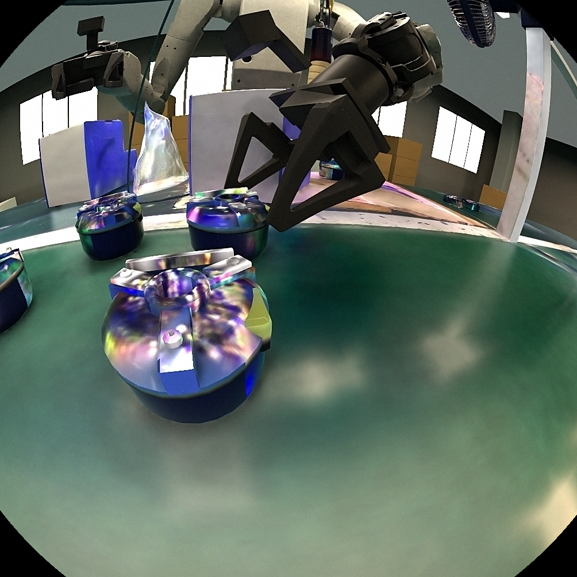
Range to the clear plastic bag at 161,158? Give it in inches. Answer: about 13.9 inches
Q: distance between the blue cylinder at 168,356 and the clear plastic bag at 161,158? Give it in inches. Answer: about 16.6 inches
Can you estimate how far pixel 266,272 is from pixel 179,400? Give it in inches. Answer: about 4.8 inches
